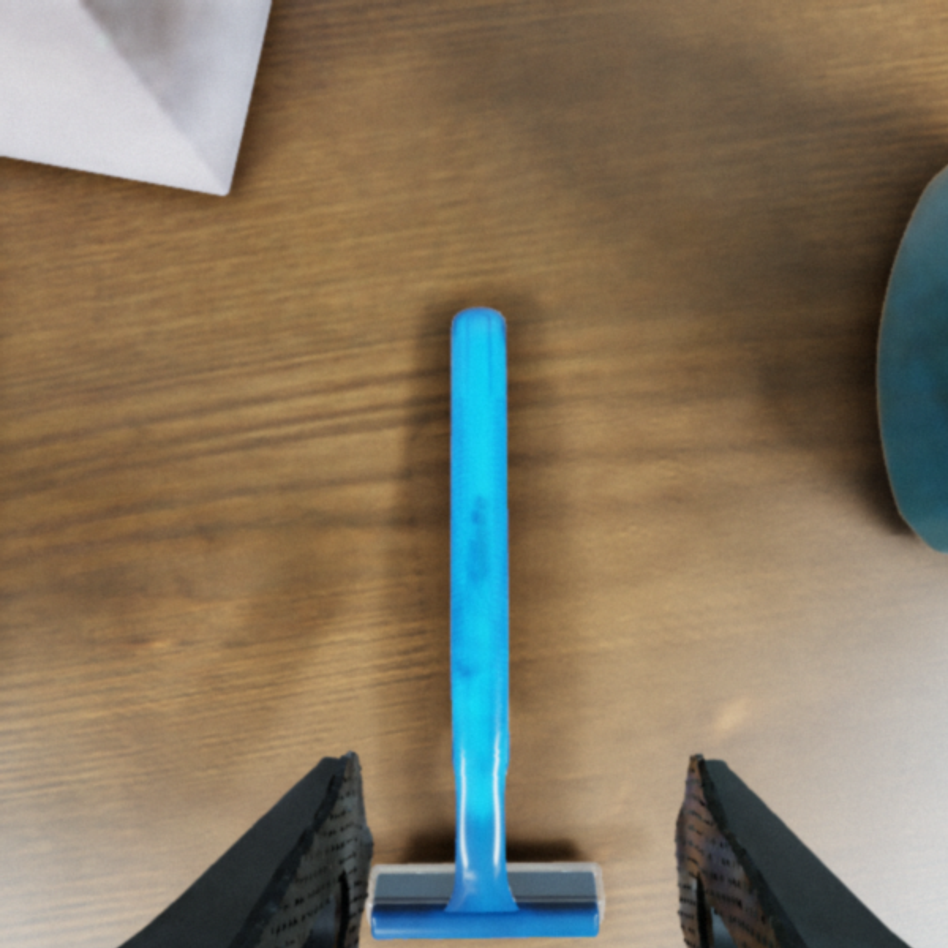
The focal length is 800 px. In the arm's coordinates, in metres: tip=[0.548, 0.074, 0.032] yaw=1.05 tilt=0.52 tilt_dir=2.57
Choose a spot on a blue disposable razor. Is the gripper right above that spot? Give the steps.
Blue disposable razor: pixel (476, 560)
Where the gripper would land: (514, 698)
Gap right in the image ≈ -0.007 m
Gap up in the image ≈ 0.026 m
Image right, in the arm's axes = (cos(yaw), sin(yaw)) = (cos(1.05), sin(1.05)) = (0.498, 0.867)
Image up, in the arm's axes = (-sin(yaw), cos(yaw)) = (-0.867, 0.498)
Move = gap right · image right + gap up · image up = -0.007 · (0.498, 0.867) + 0.026 · (-0.867, 0.498) = (-0.026, 0.007) m
New position = tip + move = (0.548, 0.074) + (-0.026, 0.007) = (0.522, 0.081) m
Length of the move = √((-0.026)² + 0.007²) = 0.027 m
Lined up (within 0.02 m)? 0.027 ≥ 0.02, so no
